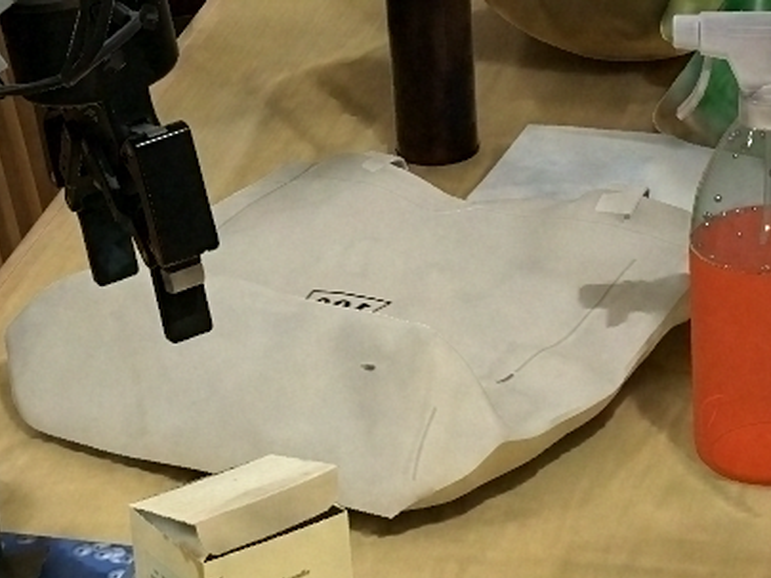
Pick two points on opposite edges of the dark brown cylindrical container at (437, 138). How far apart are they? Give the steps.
Real size ≈ 5.4 cm
Edge pixels: (391, 84), (475, 79)
Size in the image = √((475 - 391)² + (84 - 79)²) = 84 px
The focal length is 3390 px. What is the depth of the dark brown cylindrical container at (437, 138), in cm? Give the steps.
Depth = focal length × real size / size in the image = 3390 × 5.4 / 84 = 217.9 cm
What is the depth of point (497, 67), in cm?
233.3
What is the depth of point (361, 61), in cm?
236.2
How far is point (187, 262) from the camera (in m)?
1.499
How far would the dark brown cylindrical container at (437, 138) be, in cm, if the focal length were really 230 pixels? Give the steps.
Depth = focal length × real size / size in the image = 230 × 5.4 / 84 = 14.8 cm
